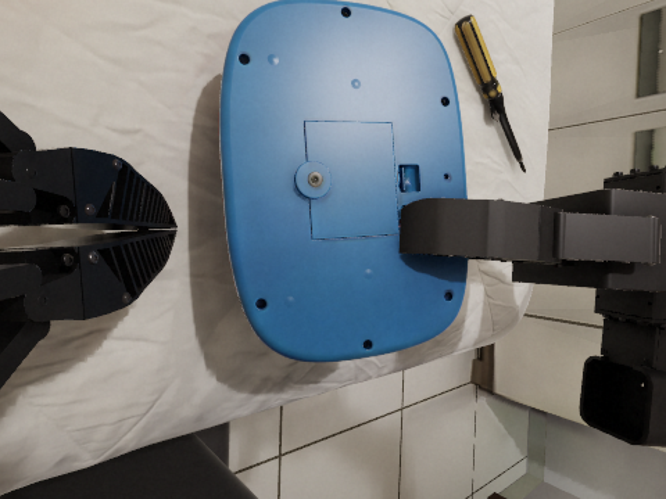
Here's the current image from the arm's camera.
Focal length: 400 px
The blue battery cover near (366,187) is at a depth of 198 mm.
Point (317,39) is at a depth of 192 mm.
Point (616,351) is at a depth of 274 mm.
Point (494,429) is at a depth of 1753 mm.
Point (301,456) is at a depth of 1089 mm.
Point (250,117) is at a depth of 183 mm.
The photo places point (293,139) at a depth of 189 mm.
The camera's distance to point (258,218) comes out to 184 mm.
